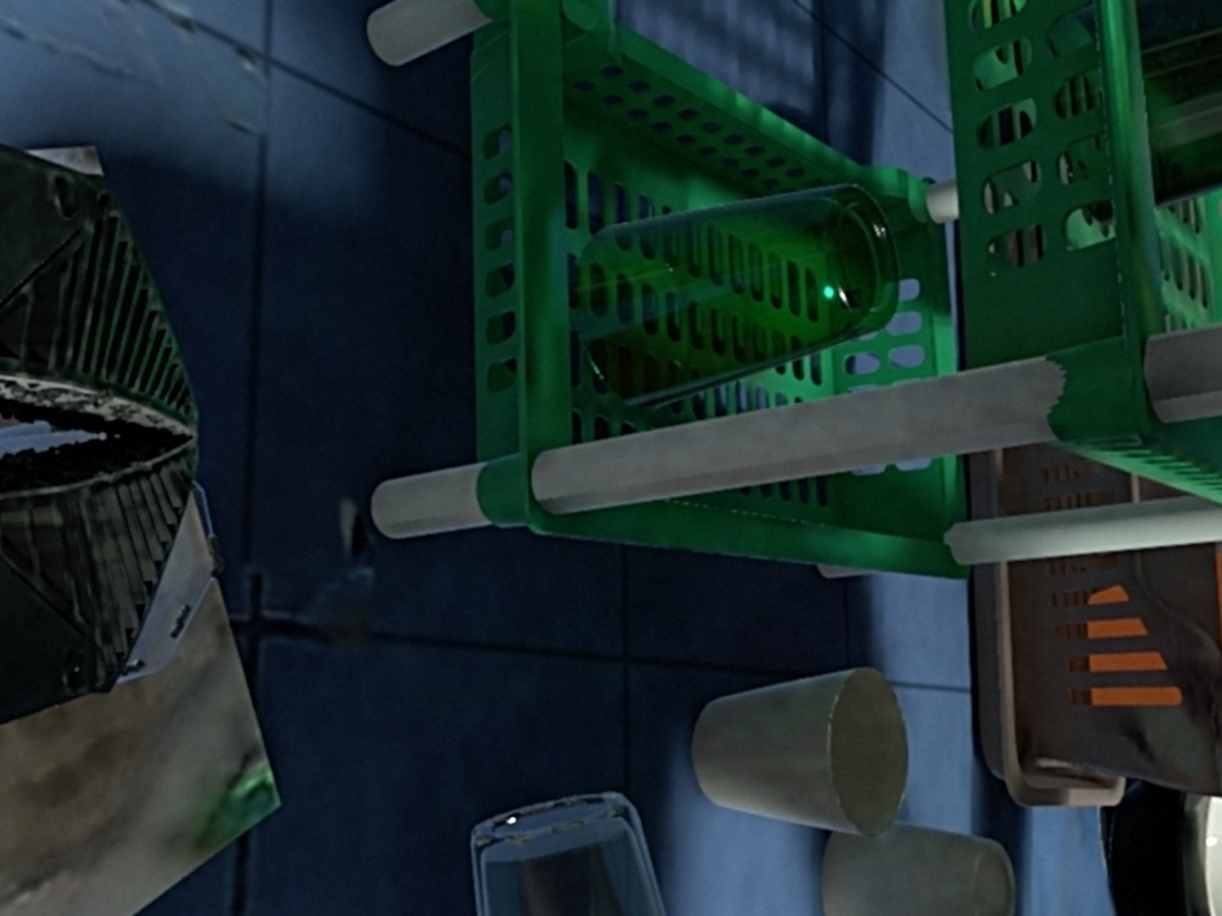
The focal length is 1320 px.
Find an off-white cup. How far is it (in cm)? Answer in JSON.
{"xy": [763, 756], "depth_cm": 58.6}
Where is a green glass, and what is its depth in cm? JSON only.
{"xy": [777, 260], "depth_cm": 50.3}
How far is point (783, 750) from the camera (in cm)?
57.8
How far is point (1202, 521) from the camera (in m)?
0.607
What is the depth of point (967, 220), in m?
0.384
